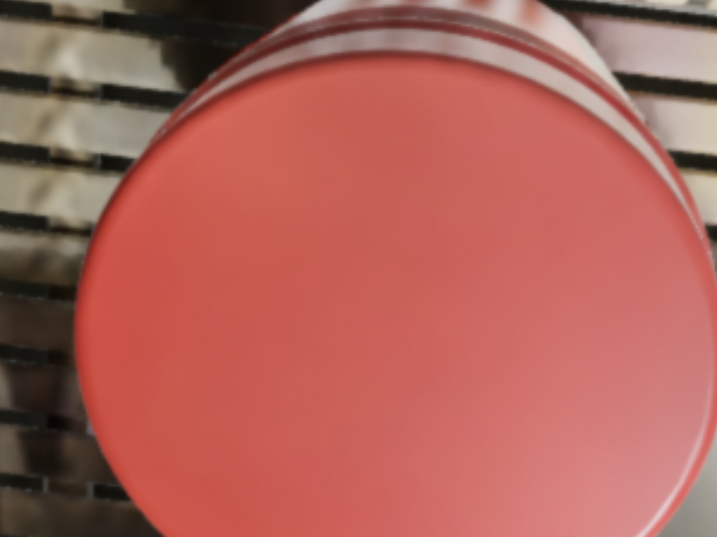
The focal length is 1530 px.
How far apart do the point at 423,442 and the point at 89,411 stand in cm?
3.3

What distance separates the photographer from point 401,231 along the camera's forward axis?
14.7cm

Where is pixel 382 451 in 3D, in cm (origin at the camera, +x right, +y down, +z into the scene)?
(0.2, 1.8, 15.2)

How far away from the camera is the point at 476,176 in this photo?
0.146 m

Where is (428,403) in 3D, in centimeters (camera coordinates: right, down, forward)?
(0.7, 1.3, 15.1)

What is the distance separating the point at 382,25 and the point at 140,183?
3.2 centimetres

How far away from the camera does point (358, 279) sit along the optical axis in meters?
0.149

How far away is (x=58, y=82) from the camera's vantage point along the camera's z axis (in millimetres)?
279

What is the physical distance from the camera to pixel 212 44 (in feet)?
0.895

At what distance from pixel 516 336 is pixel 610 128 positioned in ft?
0.073

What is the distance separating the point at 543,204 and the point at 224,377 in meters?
0.036

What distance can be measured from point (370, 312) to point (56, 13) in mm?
147

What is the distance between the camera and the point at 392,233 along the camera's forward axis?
14.7 cm

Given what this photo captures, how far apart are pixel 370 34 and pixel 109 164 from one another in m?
0.138

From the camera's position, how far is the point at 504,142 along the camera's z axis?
0.145 metres

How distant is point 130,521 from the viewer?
0.969ft

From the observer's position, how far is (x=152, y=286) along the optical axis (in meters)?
0.150

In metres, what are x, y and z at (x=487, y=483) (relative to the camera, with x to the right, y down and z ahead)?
(0.013, 0.021, 0.152)
